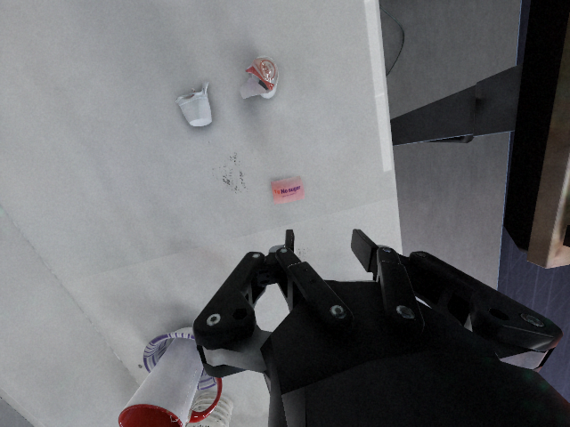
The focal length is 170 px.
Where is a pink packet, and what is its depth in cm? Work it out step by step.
Pixel: (289, 189)
Edge pixels: (272, 193), (303, 186)
Size in the image = sqrt((303 - 272)**2 + (193 - 186)**2) = 32 px
Physical size ~ 4.7 cm
Depth = focal length * physical size / size in the image = 170 * 4.7 / 32 = 25.0 cm
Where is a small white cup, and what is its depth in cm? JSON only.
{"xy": [200, 109], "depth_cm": 20.9}
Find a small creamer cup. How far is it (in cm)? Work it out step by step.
Pixel: (266, 75)
Edge pixels: (249, 75), (276, 82)
Size in the image = sqrt((276 - 249)**2 + (82 - 75)**2) = 28 px
Physical size ~ 3.1 cm
Depth = focal length * physical size / size in the image = 170 * 3.1 / 28 = 18.8 cm
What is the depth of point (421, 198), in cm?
112.6
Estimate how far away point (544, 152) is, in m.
0.287
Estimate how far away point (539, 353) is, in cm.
6.4
